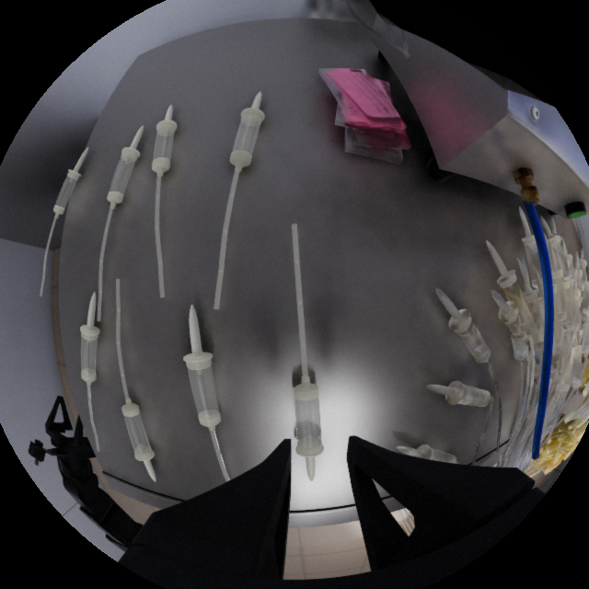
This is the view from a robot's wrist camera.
Is the gap between the camera and the spot at pixel [256, 99] smaller than 20 centimeters? Write 1 for yes and 0 for no.
1
Is the gap between the camera and the blue air hose at [537, 236] smaller than 4 centimeters? Write 1 for yes and 0 for no.
0
Is the gap between the camera and the spot at pixel [459, 265] smaller than 23 centimeters? Write 1 for yes and 0 for no.
1
Is the gap between the camera and the spot at pixel [261, 216] smaller than 30 centimeters? Write 1 for yes and 0 for no.
1
Is the gap between the camera and the spot at pixel [371, 86] smaller than 6.7 centimeters? Write 1 for yes and 0 for no.
0
Is the gap between the camera and the spot at pixel [131, 325] smaller than 20 centimeters? Write 1 for yes and 0 for no.
1
